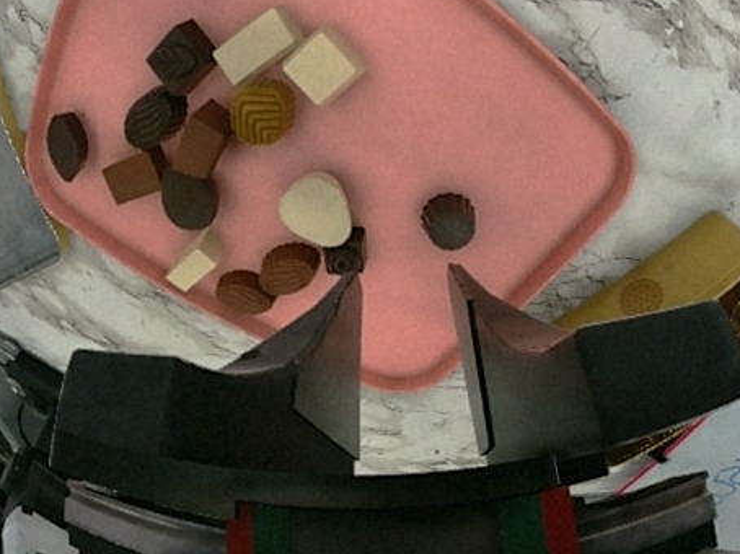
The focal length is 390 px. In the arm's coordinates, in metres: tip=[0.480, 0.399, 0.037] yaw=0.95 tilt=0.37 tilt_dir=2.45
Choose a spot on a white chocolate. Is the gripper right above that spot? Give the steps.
White chocolate: at (256, 56)
Spot straight below the gripper: (397, 197)
Offset right in the image ≈ -0.052 m
Offset up in the image ≈ 0.078 m
Image right, in the arm's axes = (cos(yaw), sin(yaw)) = (cos(0.95), sin(0.95)) = (0.582, 0.813)
Image up, in the arm's axes = (-sin(yaw), cos(yaw)) = (-0.813, 0.582)
Move = offset right × image right + offset up × image up = -0.052 × (0.582, 0.813) + 0.078 × (-0.813, 0.582) = (-0.094, 0.003) m
Target = tip + move = (0.480, 0.399) + (-0.094, 0.003) = (0.386, 0.402) m
Distance to move = √((-0.094)² + 0.003²) = 0.094 m
Lined up (within 0.02 m)? 0.094 ≥ 0.02, so no
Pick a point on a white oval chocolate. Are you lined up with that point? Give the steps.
White oval chocolate: at (318, 211)
Spot straight below the gripper: (397, 197)
Offset right in the image ≈ -0.037 m
Offset up in the image ≈ 0.005 m, after correcting for the viewing angle (in raw pixels, the point is below the landing spot)
Image right, in the arm's axes = (cos(yaw), sin(yaw)) = (cos(0.95), sin(0.95)) = (0.582, 0.813)
Image up, in the arm's axes = (-sin(yaw), cos(yaw)) = (-0.813, 0.582)
Move = offset right × image right + offset up × image up = -0.037 × (0.582, 0.813) + 0.005 × (-0.813, 0.582) = (-0.026, -0.027) m
Target = tip + move = (0.480, 0.399) + (-0.026, -0.027) = (0.454, 0.372) m
Distance to move = √((-0.026)² + (-0.027)²) = 0.037 m
Lined up (within 0.02 m)? 0.037 ≥ 0.02, so no
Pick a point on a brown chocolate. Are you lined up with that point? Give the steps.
Brown chocolate: at (206, 134)
Spot straight below the gripper: (397, 197)
Offset right in the image ≈ -0.076 m
Offset up in the image ≈ 0.051 m
Image right, in the arm's axes = (cos(yaw), sin(yaw)) = (cos(0.95), sin(0.95)) = (0.582, 0.813)
Image up, in the arm's axes = (-sin(yaw), cos(yaw)) = (-0.813, 0.582)
Move = offset right × image right + offset up × image up = -0.076 × (0.582, 0.813) + 0.051 × (-0.813, 0.582) = (-0.086, -0.032) m
Target = tip + move = (0.480, 0.399) + (-0.086, -0.032) = (0.394, 0.367) m
Distance to move = √((-0.086)² + (-0.032)²) = 0.092 m
Lined up (within 0.02 m)? 0.092 ≥ 0.02, so no
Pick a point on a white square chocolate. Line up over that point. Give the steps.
White square chocolate: at (313, 69)
Spot straight below the gripper: (397, 197)
Offset right in the image ≈ -0.028 m
Offset up in the image ≈ 0.068 m
Image right, in the arm's axes = (cos(yaw), sin(yaw)) = (cos(0.95), sin(0.95)) = (0.582, 0.813)
Image up, in the arm's axes = (-sin(yaw), cos(yaw)) = (-0.813, 0.582)
Move = offset right × image right + offset up × image up = -0.028 × (0.582, 0.813) + 0.068 × (-0.813, 0.582) = (-0.072, 0.017) m
Target = tip + move = (0.480, 0.399) + (-0.072, 0.017) = (0.408, 0.416) m
Distance to move = √((-0.072)² + 0.017²) = 0.074 m
Lined up to begin with (within 0.02 m)? 0.074 ≥ 0.02, so no
